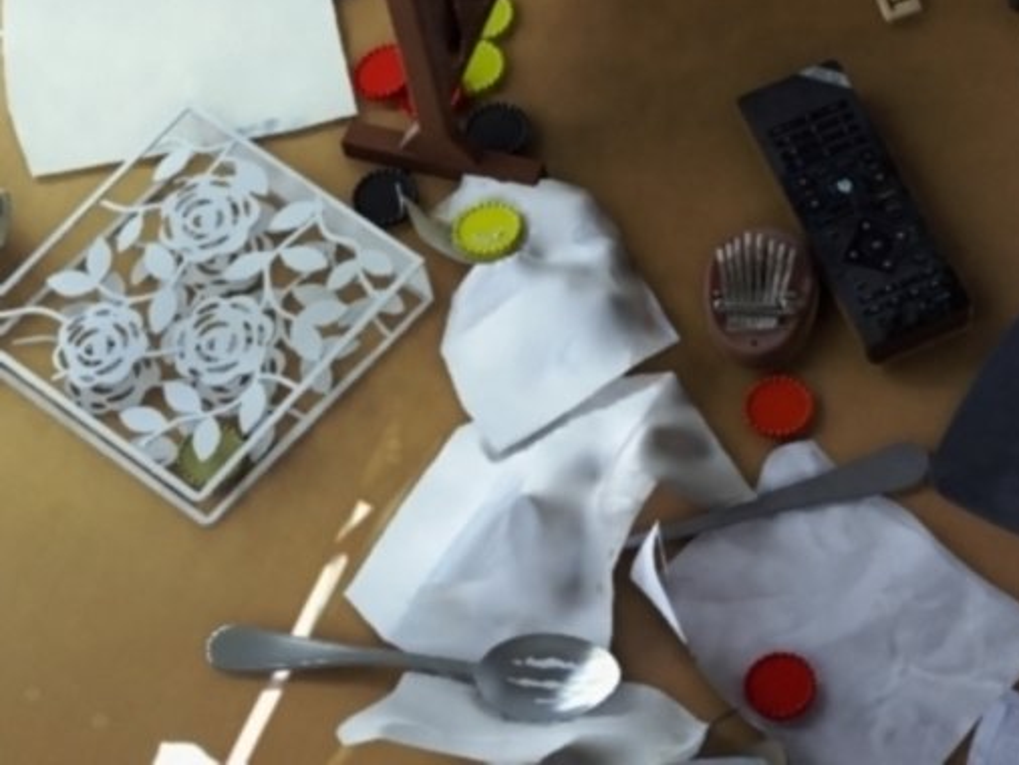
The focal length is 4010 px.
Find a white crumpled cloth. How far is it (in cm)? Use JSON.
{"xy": [522, 298], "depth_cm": 184.8}
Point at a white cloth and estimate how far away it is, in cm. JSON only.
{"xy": [732, 604], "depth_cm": 178.7}
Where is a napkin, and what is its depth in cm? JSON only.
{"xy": [532, 532], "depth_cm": 175.8}
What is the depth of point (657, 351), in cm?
183.6
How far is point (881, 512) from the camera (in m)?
1.813
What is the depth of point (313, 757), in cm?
175.0
